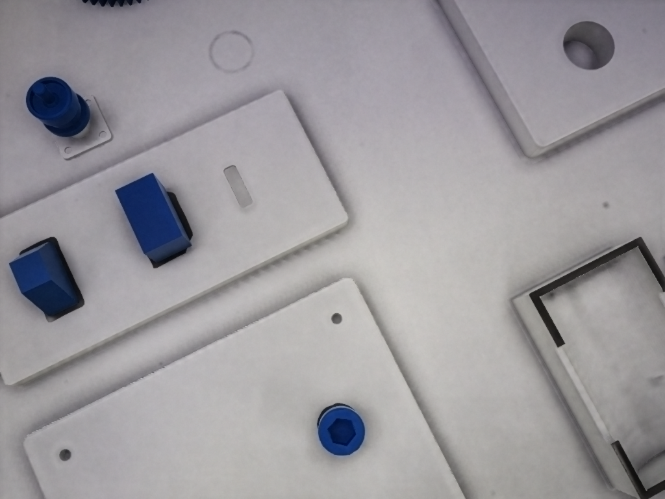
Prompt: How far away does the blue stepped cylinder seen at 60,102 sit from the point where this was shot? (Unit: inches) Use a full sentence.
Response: The depth at the blue stepped cylinder seen at 60,102 is 7.9 inches.

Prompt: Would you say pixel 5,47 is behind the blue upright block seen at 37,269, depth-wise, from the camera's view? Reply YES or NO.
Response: YES

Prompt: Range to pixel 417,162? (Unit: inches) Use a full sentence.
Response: Relative to the camera, pixel 417,162 sits at a depth of 8.8 inches.

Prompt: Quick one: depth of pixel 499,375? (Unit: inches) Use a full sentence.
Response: Seen from the camera, pixel 499,375 lies at a depth of 8.4 inches.

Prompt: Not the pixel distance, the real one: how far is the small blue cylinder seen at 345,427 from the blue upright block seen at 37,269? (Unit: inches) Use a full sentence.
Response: Measured in 3D, the distance from the small blue cylinder seen at 345,427 to the blue upright block seen at 37,269 is 3.9 inches.

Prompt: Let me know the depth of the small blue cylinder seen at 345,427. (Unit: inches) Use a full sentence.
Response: The estimated depth of the small blue cylinder seen at 345,427 from the camera is 7.4 inches.

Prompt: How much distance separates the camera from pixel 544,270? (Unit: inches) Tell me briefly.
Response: The camera is separated from pixel 544,270 by 8.6 inches.

